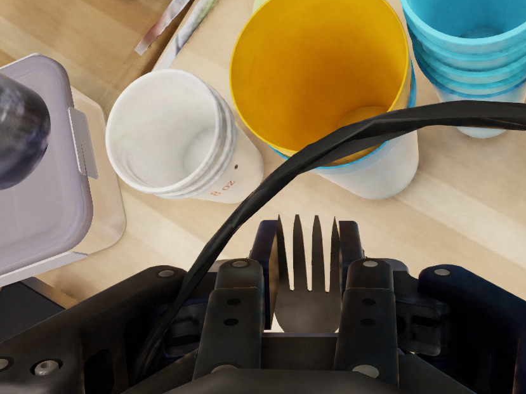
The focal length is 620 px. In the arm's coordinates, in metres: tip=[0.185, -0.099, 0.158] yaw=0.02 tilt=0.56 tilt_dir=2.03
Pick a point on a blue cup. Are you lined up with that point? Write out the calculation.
Blue cup: at (453, 73)
Going straight down, the gripper lands at: (404, 288)
Gap right in the picture ≈ 0.047 m
Gap up in the picture ≈ 0.098 m
Picture right, in the arm's axes = (cos(yaw), sin(yaw)) = (cos(0.02), sin(0.02)) = (1.000, 0.020)
Picture up, in the arm's axes = (-sin(yaw), cos(yaw)) = (-0.020, 1.000)
Move = gap right × picture right + gap up × picture up = 0.047 × (1.000, 0.020) + 0.098 × (-0.020, 1.000) = (0.045, 0.099) m
Target = tip + move = (0.185, -0.099) + (0.045, 0.099) = (0.230, 0.000) m
Length of the move = √(0.045² + 0.099²) = 0.109 m
Lined up (within 0.02 m)? 0.109 ≥ 0.02, so no
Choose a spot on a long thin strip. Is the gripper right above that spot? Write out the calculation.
Long thin strip: at (170, 12)
Going straight down, the gripper lands at: (404, 288)
Gap right in the picture ≈ -0.200 m
Gap up in the picture ≈ 0.242 m
Picture right, in the arm's axes = (cos(yaw), sin(yaw)) = (cos(0.02), sin(0.02)) = (1.000, 0.020)
Picture up, in the arm's axes = (-sin(yaw), cos(yaw)) = (-0.020, 1.000)
Move = gap right × picture right + gap up × picture up = -0.200 × (1.000, 0.020) + 0.242 × (-0.020, 1.000) = (-0.205, 0.238) m
Target = tip + move = (0.185, -0.099) + (-0.205, 0.238) = (-0.020, 0.139) m
Length of the move = √((-0.205)² + 0.238²) = 0.314 m
Lined up (within 0.02 m)? 0.314 ≥ 0.02, so no
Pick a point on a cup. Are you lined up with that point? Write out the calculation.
Cup: at (184, 128)
Going straight down, the gripper lands at: (404, 288)
Gap right in the picture ≈ -0.154 m
Gap up in the picture ≈ 0.116 m
Picture right, in the arm's axes = (cos(yaw), sin(yaw)) = (cos(0.02), sin(0.02)) = (1.000, 0.020)
Picture up, in the arm's axes = (-sin(yaw), cos(yaw)) = (-0.020, 1.000)
Move = gap right × picture right + gap up × picture up = -0.154 × (1.000, 0.020) + 0.116 × (-0.020, 1.000) = (-0.156, 0.113) m
Target = tip + move = (0.185, -0.099) + (-0.156, 0.113) = (0.029, 0.014) m
Length of the move = √((-0.156)² + 0.113²) = 0.193 m
Lined up (within 0.02 m)? 0.193 ≥ 0.02, so no
